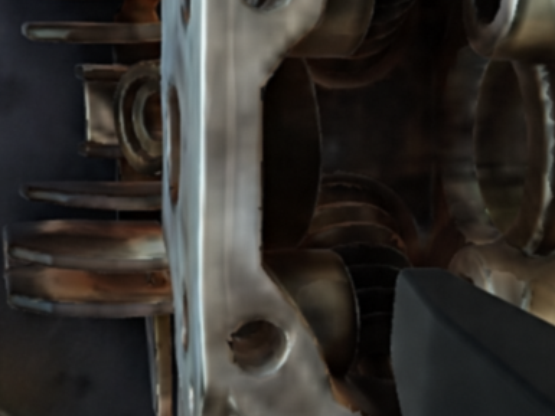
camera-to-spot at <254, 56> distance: 110mm
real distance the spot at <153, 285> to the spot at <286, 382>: 63mm
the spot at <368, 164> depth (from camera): 168mm
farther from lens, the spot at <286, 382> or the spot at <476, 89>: the spot at <476, 89>
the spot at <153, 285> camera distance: 175mm
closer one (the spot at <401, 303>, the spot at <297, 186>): the spot at <401, 303>
